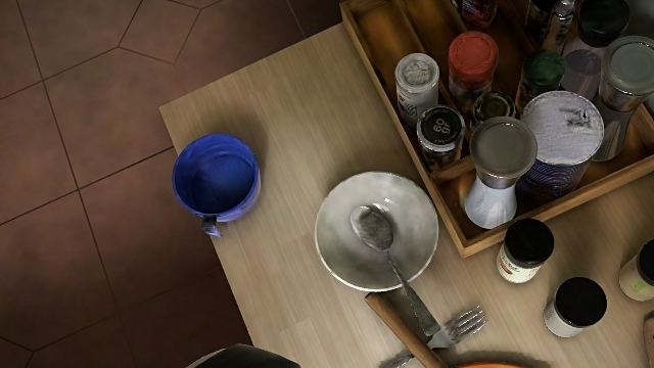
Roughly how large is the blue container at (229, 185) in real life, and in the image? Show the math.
Actual size ≈ 11.0 cm
Edge pixels: (185, 148), (248, 210)
Size in the image = sqrt((248 - 185)^2 + (210 - 148)^2) = 88 px
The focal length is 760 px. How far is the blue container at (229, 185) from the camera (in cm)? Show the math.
Depth = focal length * actual size / size in the image = 760 * 11.0 / 88 = 95.0 cm
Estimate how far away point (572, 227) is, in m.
0.90
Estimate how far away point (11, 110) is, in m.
2.13
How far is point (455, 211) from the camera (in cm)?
91.2
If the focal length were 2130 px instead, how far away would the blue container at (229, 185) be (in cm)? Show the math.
Depth = focal length * actual size / size in the image = 2130 * 11.0 / 88 = 266.2 cm
